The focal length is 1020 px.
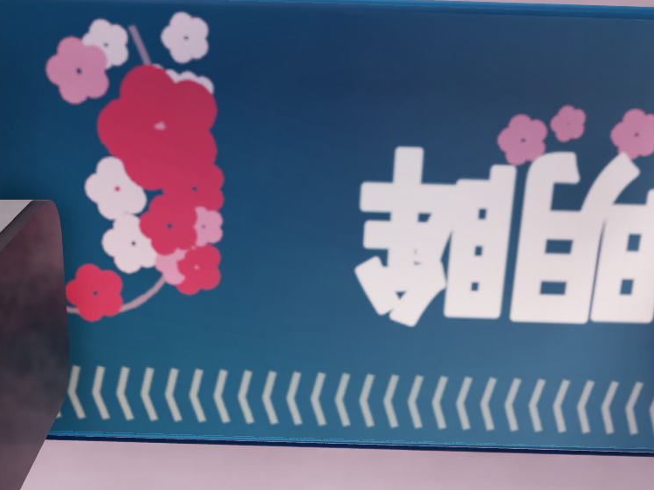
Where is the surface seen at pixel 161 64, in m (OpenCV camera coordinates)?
(-0.019, -0.020, 0.115)

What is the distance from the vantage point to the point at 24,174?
0.389ft

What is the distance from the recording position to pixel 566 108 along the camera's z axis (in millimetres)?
118

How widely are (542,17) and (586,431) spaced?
0.05 meters

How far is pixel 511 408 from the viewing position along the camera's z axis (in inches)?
5.18

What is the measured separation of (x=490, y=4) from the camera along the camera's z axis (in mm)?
114

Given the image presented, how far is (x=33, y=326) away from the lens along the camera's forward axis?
0.09m

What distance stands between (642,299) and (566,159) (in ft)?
0.07

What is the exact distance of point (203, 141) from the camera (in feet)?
0.39

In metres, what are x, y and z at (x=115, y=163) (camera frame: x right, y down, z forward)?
(-0.025, -0.010, 0.118)

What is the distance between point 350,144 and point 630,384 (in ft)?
0.16

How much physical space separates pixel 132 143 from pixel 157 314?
0.02 meters

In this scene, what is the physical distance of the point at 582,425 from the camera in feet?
0.43

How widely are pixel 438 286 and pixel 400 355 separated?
1.0cm

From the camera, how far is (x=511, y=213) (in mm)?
122

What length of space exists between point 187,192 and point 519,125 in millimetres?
39

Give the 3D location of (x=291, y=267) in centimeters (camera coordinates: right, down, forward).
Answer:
(-0.4, 0.3, 12.4)

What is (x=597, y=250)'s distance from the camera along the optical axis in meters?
0.12
